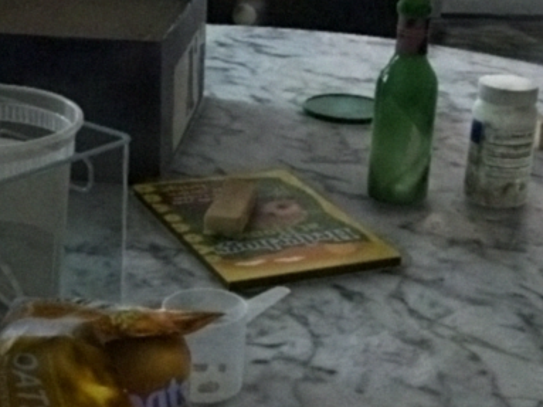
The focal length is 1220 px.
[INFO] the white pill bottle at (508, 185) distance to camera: 948 millimetres.
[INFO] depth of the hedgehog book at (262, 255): 824 millimetres.
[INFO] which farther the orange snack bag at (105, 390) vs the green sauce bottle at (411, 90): The green sauce bottle.
